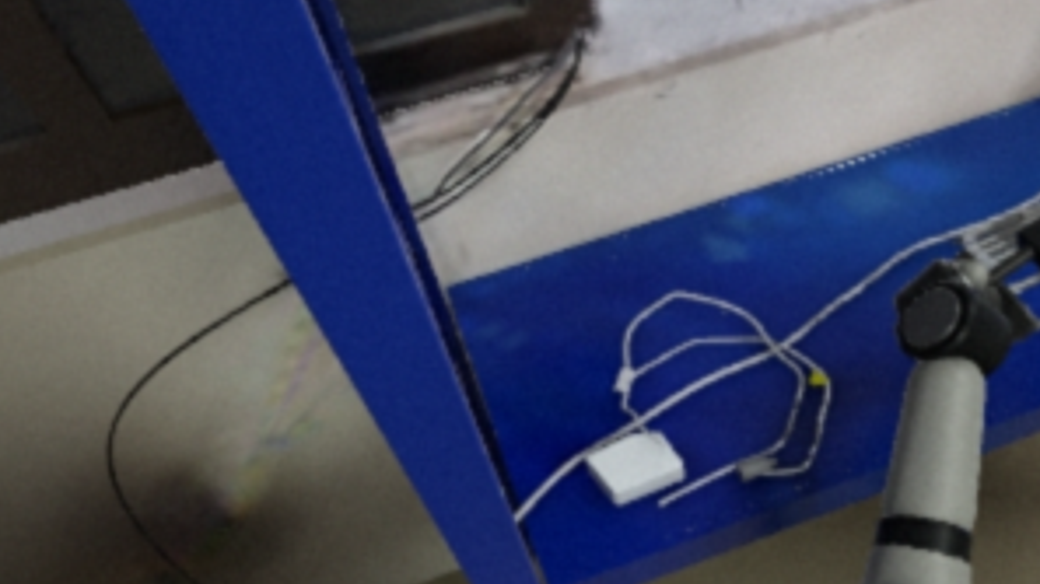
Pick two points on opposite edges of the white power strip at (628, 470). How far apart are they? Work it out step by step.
Actual span: about 7.6 cm
Opposite edges: (599, 485), (671, 449)
Span in the image = sqrt((671 - 599)^2 + (485 - 449)^2) = 80 px
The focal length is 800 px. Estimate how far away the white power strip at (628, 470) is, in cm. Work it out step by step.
Depth = focal length * actual span / span in the image = 800 * 7.6 / 80 = 76.0 cm
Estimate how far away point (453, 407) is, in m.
0.46
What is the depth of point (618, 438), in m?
0.79
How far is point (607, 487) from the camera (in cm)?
73.6
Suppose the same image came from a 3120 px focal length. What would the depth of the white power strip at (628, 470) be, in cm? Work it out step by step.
Depth = focal length * actual span / span in the image = 3120 * 7.6 / 80 = 296.4 cm
